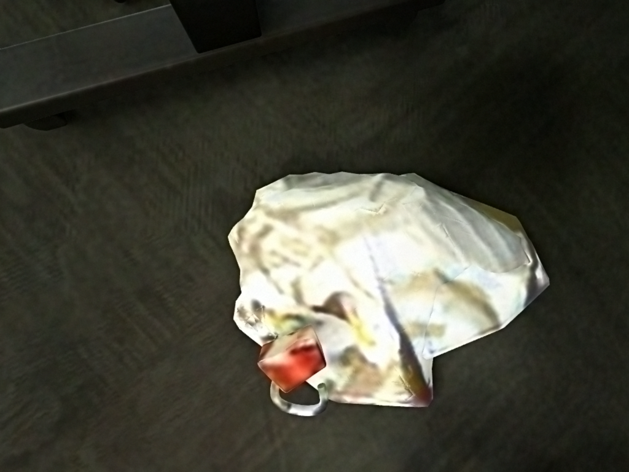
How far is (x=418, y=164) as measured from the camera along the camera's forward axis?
417 millimetres

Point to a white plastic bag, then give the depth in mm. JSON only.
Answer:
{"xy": [355, 295], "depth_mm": 339}

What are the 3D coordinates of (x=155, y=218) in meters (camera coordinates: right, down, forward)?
(-0.238, -0.026, 0.379)

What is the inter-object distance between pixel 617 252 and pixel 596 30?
0.398 metres

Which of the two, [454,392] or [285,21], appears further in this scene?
[454,392]

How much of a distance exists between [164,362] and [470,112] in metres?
0.629

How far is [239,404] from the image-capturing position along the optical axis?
38.4 cm

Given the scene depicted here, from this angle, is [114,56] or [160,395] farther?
[160,395]

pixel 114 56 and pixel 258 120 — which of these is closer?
pixel 114 56

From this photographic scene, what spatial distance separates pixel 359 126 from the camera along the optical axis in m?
0.410

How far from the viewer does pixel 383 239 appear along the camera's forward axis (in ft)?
1.022

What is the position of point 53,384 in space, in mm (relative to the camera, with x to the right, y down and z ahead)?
(-373, 212, 362)

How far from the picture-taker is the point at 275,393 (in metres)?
0.343

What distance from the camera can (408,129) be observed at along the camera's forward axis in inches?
16.41

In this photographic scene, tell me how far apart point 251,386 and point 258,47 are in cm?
47.6

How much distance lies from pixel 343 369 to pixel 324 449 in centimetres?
15.2

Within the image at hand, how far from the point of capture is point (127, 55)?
12.00 inches

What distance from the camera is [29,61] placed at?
0.977 feet
